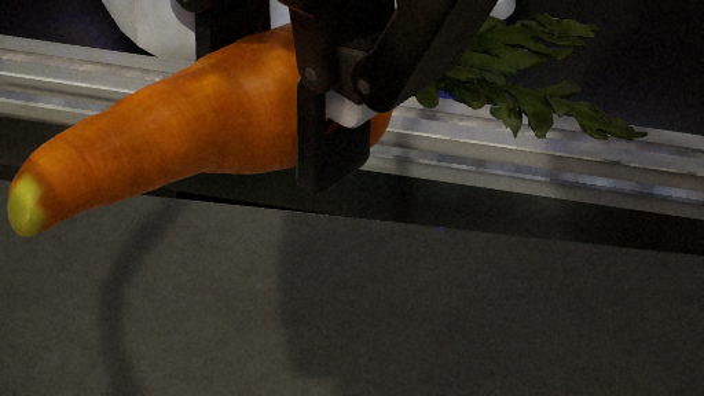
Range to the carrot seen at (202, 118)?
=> 0.675 m
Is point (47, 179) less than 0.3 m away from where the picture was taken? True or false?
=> False
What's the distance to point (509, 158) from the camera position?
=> 1.027 m
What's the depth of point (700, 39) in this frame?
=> 1.108 m
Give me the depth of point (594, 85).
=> 1.084 m
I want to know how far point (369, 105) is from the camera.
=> 0.664 m
